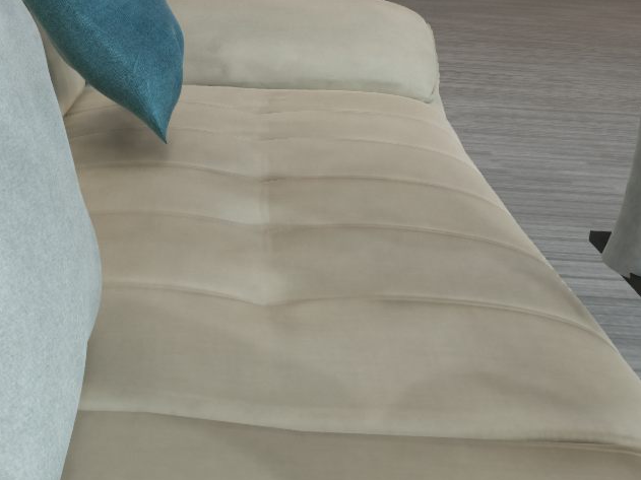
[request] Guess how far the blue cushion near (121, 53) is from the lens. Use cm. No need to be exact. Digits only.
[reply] 136
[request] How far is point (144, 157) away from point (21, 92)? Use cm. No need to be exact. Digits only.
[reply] 76
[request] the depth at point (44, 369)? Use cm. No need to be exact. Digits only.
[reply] 62
